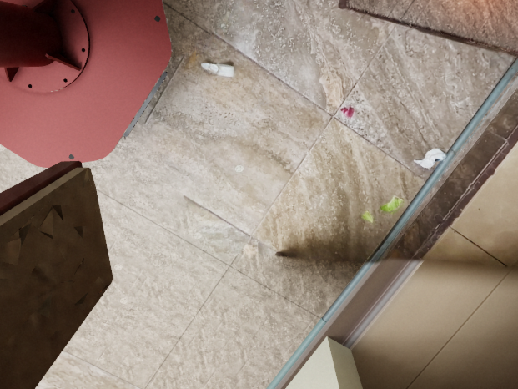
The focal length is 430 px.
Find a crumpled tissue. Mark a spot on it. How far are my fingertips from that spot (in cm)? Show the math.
Where the fingertips would meet: at (317, 221), depth ≈ 7.4 cm
Crumpled tissue: at (435, 154), depth ≈ 133.6 cm
Forward = object depth - fingertip depth = 133.6 - 7.4 = 126.2 cm
Right of the fingertips ≈ 48.8 cm
Down from the fingertips ≈ -10.4 cm
Straight-line distance = √(forward² + right² + down²) = √(126.2² + 48.8² + (-10.4)²) = 135.7 cm
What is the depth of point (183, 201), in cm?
138.0
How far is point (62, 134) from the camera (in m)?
1.076
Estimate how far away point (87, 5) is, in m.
0.995
